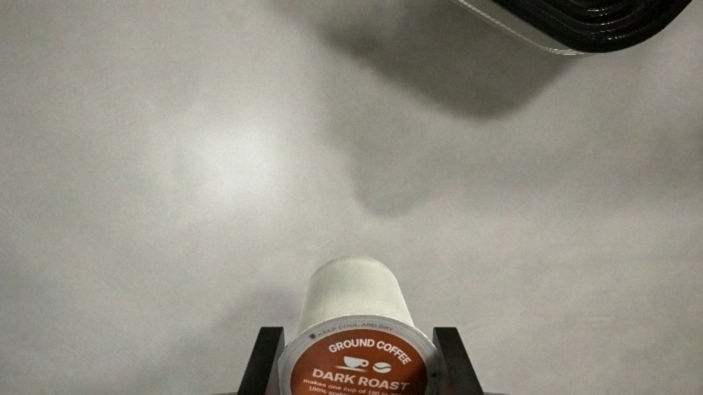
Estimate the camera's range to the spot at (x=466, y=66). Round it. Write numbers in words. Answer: nineteen centimetres
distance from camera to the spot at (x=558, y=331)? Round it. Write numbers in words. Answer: twenty-six centimetres
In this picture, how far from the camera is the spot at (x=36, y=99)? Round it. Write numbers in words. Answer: nineteen centimetres
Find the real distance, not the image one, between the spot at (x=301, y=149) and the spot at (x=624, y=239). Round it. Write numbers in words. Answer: nineteen centimetres
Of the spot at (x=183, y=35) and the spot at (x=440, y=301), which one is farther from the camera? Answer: the spot at (x=440, y=301)
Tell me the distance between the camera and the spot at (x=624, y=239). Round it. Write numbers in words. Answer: twenty-three centimetres
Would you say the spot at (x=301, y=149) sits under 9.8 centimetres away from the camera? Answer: no
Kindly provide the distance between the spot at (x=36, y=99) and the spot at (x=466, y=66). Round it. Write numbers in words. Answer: twenty centimetres
